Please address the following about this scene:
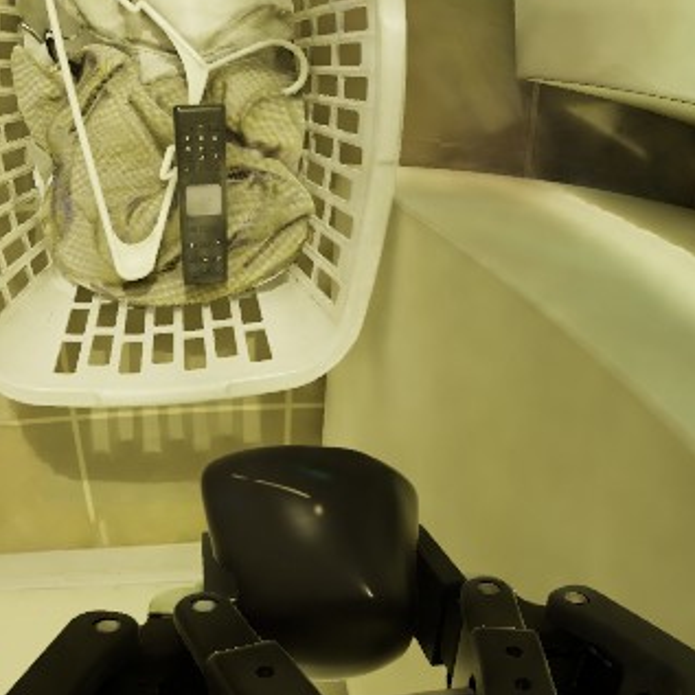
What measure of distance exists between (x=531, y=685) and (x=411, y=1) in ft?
2.646

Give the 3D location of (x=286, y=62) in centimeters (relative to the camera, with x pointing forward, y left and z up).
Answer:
(67.7, 5.5, 32.5)

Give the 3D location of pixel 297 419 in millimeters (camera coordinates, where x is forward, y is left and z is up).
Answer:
(930, 74, -106)

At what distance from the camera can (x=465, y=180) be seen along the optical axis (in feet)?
2.432

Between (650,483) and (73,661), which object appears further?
(650,483)

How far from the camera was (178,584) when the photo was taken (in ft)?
3.010

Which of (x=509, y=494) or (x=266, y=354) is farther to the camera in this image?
(x=266, y=354)

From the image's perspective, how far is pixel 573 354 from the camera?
301 mm

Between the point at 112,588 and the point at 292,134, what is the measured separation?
0.712 meters

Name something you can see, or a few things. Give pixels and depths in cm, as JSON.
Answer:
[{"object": "white clothes hanger", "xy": [137, 255], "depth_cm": 64.9}]

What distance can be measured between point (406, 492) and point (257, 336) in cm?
72.8

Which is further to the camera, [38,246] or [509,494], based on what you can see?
[38,246]

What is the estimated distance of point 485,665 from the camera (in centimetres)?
8.9

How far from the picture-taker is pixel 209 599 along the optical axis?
112 millimetres

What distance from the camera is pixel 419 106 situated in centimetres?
78.3

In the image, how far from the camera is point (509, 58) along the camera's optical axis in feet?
2.549

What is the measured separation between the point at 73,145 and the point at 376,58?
343mm

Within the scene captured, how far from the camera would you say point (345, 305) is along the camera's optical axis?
605 millimetres
